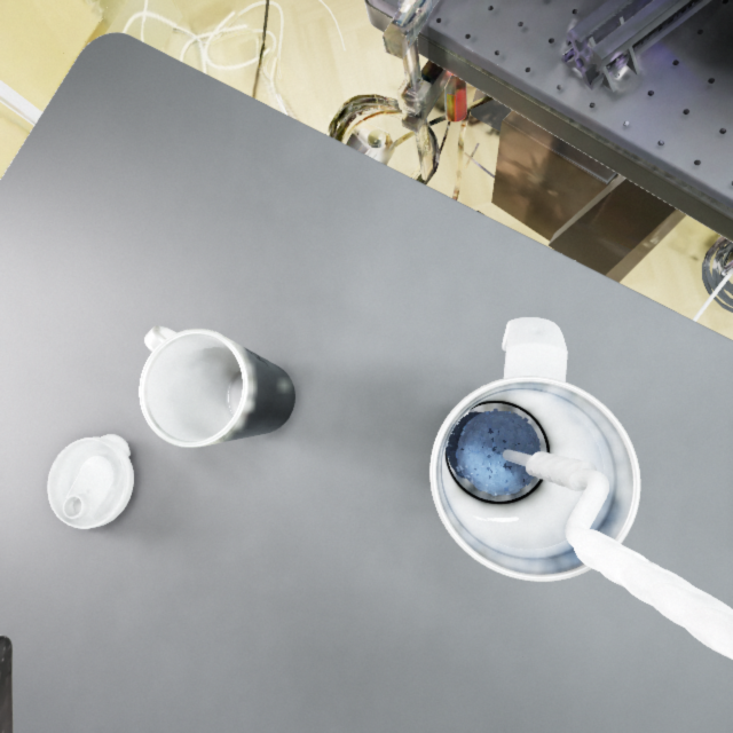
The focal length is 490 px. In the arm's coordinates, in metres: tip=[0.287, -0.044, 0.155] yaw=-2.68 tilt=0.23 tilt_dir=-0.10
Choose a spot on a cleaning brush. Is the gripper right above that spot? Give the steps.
Cleaning brush: at (503, 454)
Going straight down, the gripper lands at: (435, 504)
Gap right in the image: about 0.038 m
Gap up in the image: about 0.015 m
Image right, in the arm's axes = (cos(yaw), sin(yaw)) = (cos(-2.68), sin(-2.68)) = (-0.895, -0.445)
Image up, in the arm's axes = (-sin(yaw), cos(yaw)) = (0.445, -0.895)
Move = gap right * image right + gap up * image up = 0.038 * (-0.895, -0.445) + 0.015 * (0.445, -0.895) = (-0.027, -0.030) m
Goal = tip + move = (0.287, -0.044) + (-0.027, -0.030) = (0.260, -0.074) m
Distance to move = sqrt((-0.027)^2 + (-0.030)^2) = 0.040 m
Lined up (within 0.02 m)? 0.040 >= 0.02, so no
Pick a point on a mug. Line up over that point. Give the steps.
Mug: at (237, 386)
Going straight down, the gripper lands at: (435, 504)
Gap right in the image: about -0.199 m
Gap up in the image: about 0.072 m
Image right, in the arm's axes = (cos(yaw), sin(yaw)) = (cos(-2.68), sin(-2.68)) = (-0.895, -0.445)
Image up, in the arm's axes = (-sin(yaw), cos(yaw)) = (0.445, -0.895)
Move = gap right * image right + gap up * image up = -0.199 * (-0.895, -0.445) + 0.072 * (0.445, -0.895) = (0.210, 0.024) m
Goal = tip + move = (0.287, -0.044) + (0.210, 0.024) = (0.497, -0.020) m
Distance to move = sqrt(0.210^2 + 0.024^2) = 0.211 m
Lined up to begin with (within 0.02 m)? 0.211 >= 0.02, so no
